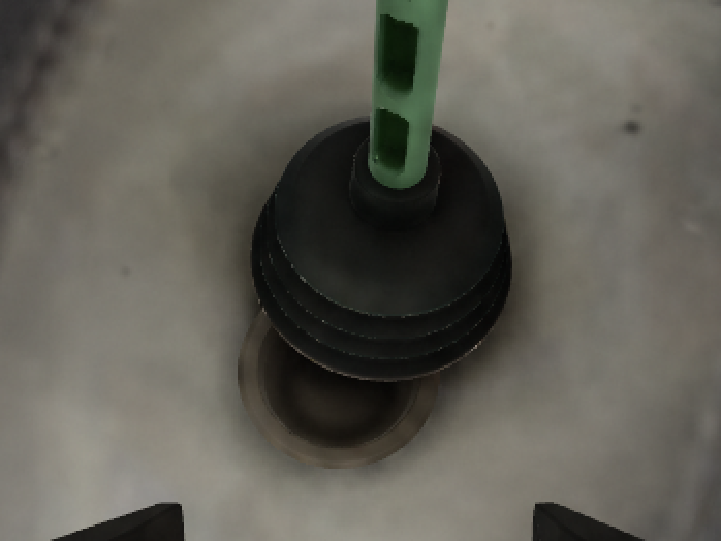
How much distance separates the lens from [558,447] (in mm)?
322

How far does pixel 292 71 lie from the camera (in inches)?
14.16

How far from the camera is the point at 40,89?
34.6 cm

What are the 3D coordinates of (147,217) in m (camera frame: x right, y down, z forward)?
(-0.080, -0.020, 0.344)

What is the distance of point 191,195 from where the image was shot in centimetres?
34.8

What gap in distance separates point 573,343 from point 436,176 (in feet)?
0.312

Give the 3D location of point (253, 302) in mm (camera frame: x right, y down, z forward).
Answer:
(-40, 12, 341)

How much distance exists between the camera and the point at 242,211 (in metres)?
0.349

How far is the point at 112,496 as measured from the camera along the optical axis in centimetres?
32.0

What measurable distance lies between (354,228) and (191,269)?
0.083m

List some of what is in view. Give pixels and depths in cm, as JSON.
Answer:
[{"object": "black plunger", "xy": [391, 213], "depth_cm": 27.7}]

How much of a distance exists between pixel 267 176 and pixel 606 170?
0.130 meters

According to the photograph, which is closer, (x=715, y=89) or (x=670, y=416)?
(x=670, y=416)

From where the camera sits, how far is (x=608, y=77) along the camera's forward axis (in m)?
0.353

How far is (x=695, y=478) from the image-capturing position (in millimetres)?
312

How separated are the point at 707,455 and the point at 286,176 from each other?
0.569 ft

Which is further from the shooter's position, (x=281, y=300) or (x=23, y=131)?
(x=23, y=131)

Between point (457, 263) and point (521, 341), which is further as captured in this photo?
point (521, 341)
